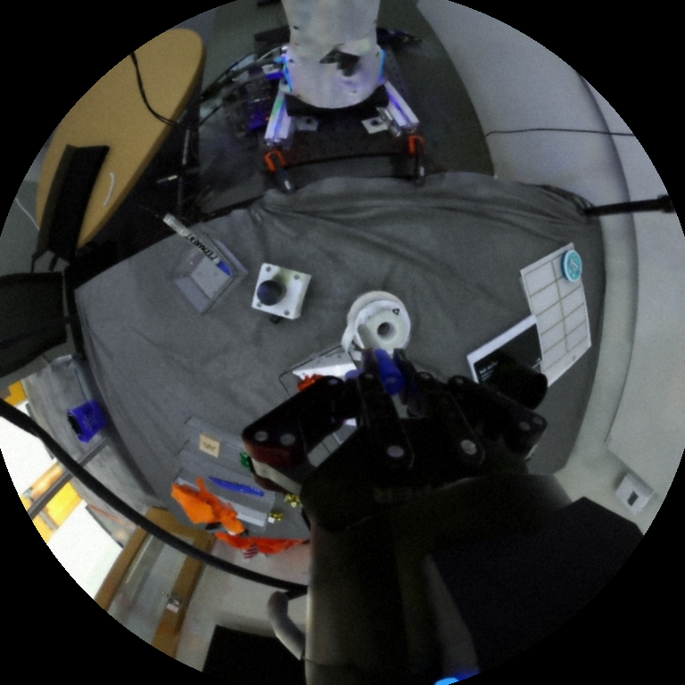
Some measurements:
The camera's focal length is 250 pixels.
[request] Which is nearest the camera out of the clear bin at (195, 294) and the orange cloth at (198, 509)?
[reply] clear bin
[request] Tell me the distance from the camera to the emergency stop box at (292, 285). Report lengths in cm. Just the number.
[reply] 36.3
[request] depth from camera for the white label sheet at (555, 306)
Report lengths in cm. Just the number.
[reply] 42.6
[request] Along the viewing direction, how far away is the clear container at (249, 517), in cm? Just the number.
[reply] 49.0
[request] Which one's further back, point (513, 404) or point (533, 326)?
[reply] point (533, 326)
